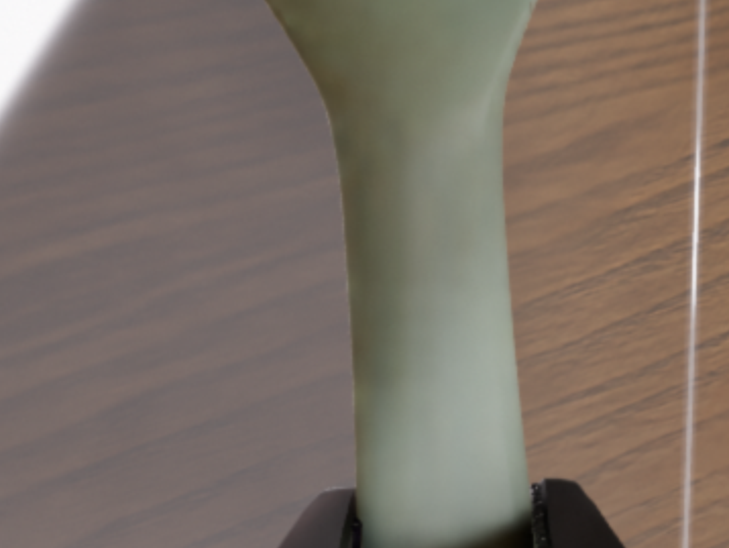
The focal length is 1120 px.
* **3D distance between the surface at column 438, row 510 and the surface at column 573, row 500:** 11 millimetres
* **sensor-to-surface at column 577, row 494 distance:** 91 millimetres
* **the surface at column 495, row 475 depth from viewpoint:** 86 millimetres
* **lens-to-surface at column 438, row 510 distance:** 87 millimetres
* **depth at the surface at column 337, row 123:** 79 millimetres
* **the surface at column 345, row 11 distance to camera:** 80 millimetres
* **the surface at column 457, row 430 distance from viewpoint:** 85 millimetres
